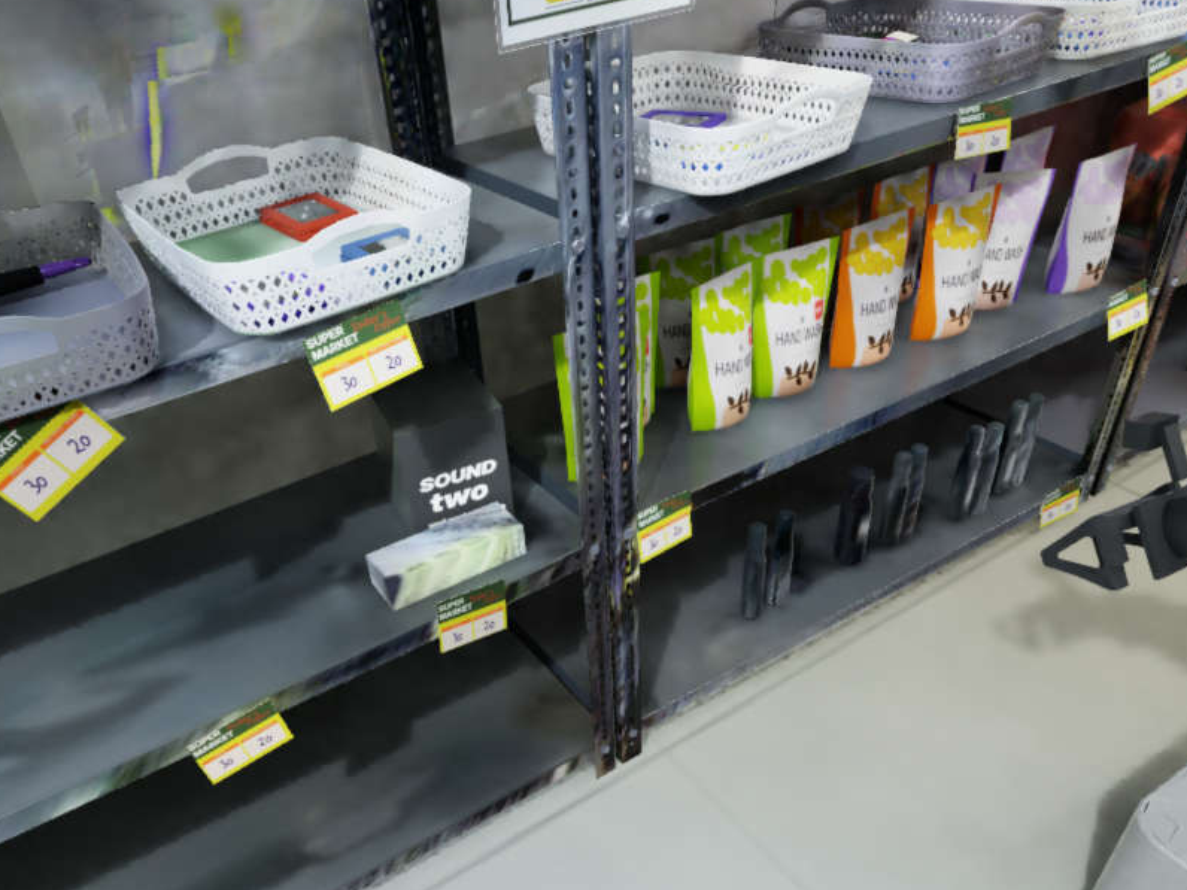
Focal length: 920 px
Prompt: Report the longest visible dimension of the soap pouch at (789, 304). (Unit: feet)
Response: 0.7 ft.

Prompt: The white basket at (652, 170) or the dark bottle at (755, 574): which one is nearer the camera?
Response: The white basket.

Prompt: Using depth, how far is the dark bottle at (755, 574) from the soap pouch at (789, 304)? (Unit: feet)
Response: 1.4 ft.

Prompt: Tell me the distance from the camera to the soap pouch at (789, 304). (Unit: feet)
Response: 4.2 ft.

